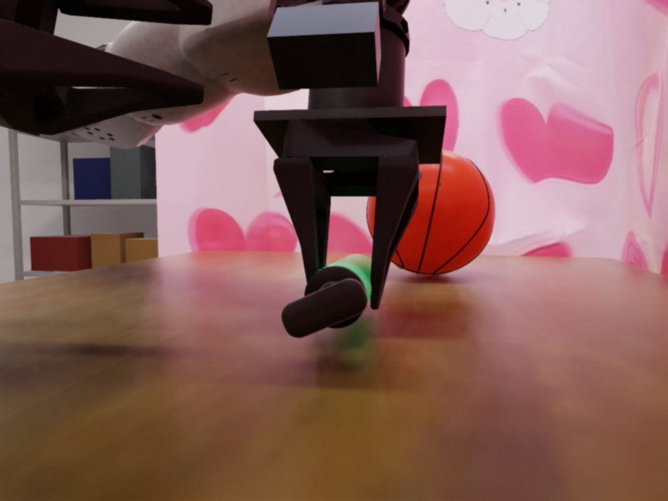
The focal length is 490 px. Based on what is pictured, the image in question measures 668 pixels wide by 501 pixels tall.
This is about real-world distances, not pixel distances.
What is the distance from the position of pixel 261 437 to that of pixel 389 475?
0.038 m

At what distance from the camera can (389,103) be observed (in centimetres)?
27.0

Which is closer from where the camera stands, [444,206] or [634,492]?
[634,492]

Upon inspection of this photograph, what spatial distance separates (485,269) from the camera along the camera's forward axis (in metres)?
0.568

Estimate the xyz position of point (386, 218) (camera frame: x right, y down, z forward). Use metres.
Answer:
(0.027, -0.017, 0.253)

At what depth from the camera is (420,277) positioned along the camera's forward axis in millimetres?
490

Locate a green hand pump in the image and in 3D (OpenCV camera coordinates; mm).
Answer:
(322,303), at (-4, 21, 194)

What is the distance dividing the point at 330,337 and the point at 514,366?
8.9cm

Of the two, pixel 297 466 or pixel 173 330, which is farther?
pixel 173 330

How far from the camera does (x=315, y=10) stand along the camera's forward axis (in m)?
0.199

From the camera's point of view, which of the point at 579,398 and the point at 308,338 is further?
the point at 308,338

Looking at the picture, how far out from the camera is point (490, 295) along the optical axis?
1.240 feet

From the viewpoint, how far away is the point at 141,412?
0.498 feet

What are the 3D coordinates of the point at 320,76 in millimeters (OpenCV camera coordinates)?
(-6, -72, 203)

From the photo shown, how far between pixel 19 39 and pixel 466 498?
20.4cm

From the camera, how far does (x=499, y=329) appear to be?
10.37 inches

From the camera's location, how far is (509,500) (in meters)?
0.104

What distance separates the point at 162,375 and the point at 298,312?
0.057m
